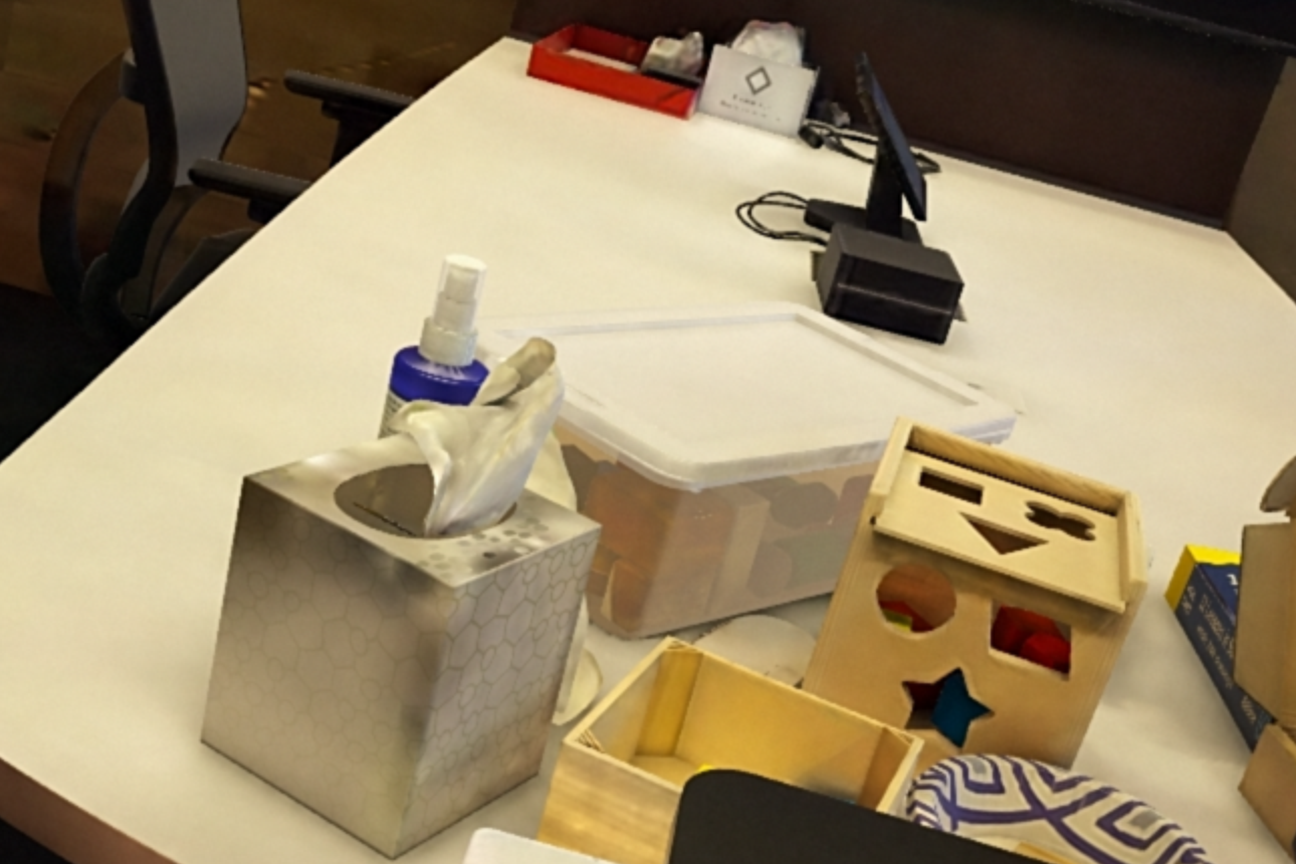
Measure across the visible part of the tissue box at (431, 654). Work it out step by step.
Real size ≈ 15.4 cm
Edge pixels: (223, 601), (560, 687)
Size in the image = √((560 - 223)² + (687 - 601)²) = 348 px
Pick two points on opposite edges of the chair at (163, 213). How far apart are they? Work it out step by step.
Real size ≈ 49.5 cm
Edge pixels: (115, 349), (239, 4)
Size in the image = √((239 - 115)² + (349 - 4)²) = 367 px
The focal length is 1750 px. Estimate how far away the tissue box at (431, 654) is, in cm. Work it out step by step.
Depth = focal length × real size / size in the image = 1750 × 15.4 / 348 = 77.4 cm
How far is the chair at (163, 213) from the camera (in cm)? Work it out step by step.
Depth = focal length × real size / size in the image = 1750 × 49.5 / 367 = 236.0 cm
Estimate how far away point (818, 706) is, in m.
0.820
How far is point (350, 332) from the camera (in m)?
1.323
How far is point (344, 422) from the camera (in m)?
1.156
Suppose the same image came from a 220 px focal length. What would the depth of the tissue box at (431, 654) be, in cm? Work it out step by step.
Depth = focal length × real size / size in the image = 220 × 15.4 / 348 = 9.7 cm
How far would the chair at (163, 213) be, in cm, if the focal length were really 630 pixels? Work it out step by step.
Depth = focal length × real size / size in the image = 630 × 49.5 / 367 = 85.0 cm
